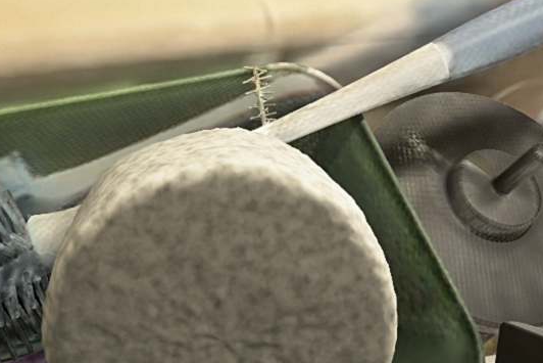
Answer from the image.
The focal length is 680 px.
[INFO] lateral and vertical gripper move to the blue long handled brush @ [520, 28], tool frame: right by 8.1 cm, up by 5.0 cm
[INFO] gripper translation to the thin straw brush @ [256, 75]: right by 1.1 cm, up by 3.6 cm, forward by 8.4 cm
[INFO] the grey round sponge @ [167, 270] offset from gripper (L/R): left by 1.2 cm
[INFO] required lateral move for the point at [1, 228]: left
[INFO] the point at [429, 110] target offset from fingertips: right by 7.8 cm, up by 1.3 cm, forward by 14.1 cm
